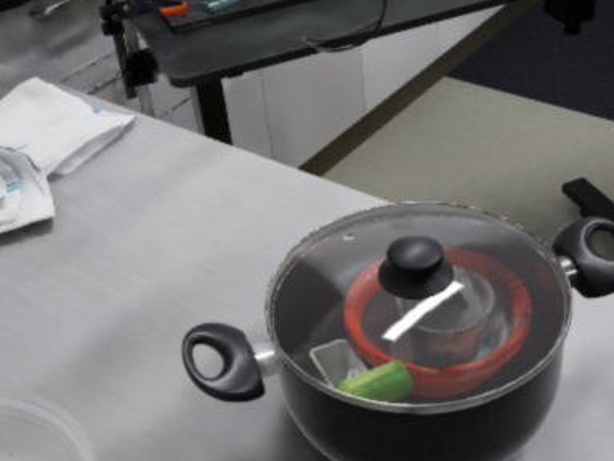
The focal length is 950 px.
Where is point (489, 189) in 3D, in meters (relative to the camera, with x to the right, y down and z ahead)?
(0.511, -0.114, 2.628)

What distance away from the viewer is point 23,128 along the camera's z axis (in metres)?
1.22

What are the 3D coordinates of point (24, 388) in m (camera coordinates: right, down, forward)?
(-0.259, 0.145, 0.884)

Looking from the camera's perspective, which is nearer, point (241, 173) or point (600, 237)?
point (241, 173)

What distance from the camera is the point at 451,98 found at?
9.996 ft

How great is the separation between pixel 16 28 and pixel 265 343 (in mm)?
1217

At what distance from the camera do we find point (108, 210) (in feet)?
3.60

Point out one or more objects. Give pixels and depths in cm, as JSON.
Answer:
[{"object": "black cooking pot", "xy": [319, 420], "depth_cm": 72.6}]

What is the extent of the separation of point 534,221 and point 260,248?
161.9cm

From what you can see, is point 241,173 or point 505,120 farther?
point 505,120

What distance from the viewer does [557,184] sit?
102.93 inches

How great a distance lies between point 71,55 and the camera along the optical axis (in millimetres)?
1879

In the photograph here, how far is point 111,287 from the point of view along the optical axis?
0.99m

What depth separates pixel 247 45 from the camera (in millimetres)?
1318

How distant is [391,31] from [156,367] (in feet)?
2.16

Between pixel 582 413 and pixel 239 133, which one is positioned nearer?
pixel 582 413

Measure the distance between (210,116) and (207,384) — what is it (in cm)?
95.7

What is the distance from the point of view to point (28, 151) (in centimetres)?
117.9
